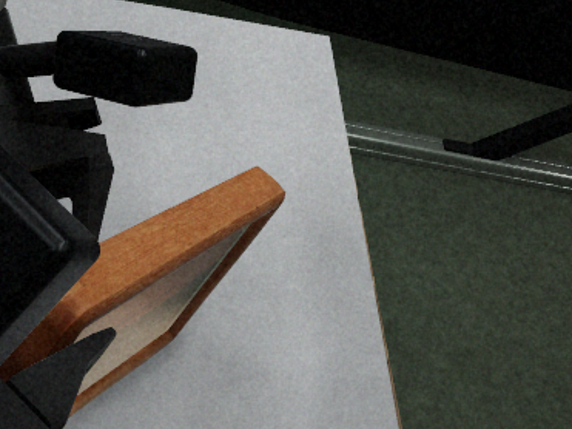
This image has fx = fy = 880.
**Question:** i need the depth for the spot at pixel (121, 59)
I need it in cm. Number only.
**Answer:** 32.8

**Question:** Which has the lower depth value, the spot at pixel (188, 173) or the spot at pixel (94, 40)?
**Answer:** spot at pixel (94, 40)

**Question:** What's the depth of the spot at pixel (316, 423) in this frame in cm? Number only.
**Answer:** 46.9

**Question:** Tell me the depth offset from the spot at pixel (312, 428) to the spot at pixel (568, 114). I need it in cm. Number only.
**Answer:** 110.0

**Question:** I want to know how far the spot at pixel (293, 176) is from the camera. I need it in cm. Number only.
**Answer:** 59.7

**Question:** Using depth, how far is the spot at pixel (94, 40) from the spot at pixel (188, 173) in cm? Number only.
**Answer:** 24.4

**Question:** How far do you reckon the spot at pixel (293, 176) is from the spot at pixel (568, 114) in cm? Number only.
**Answer:** 110.4

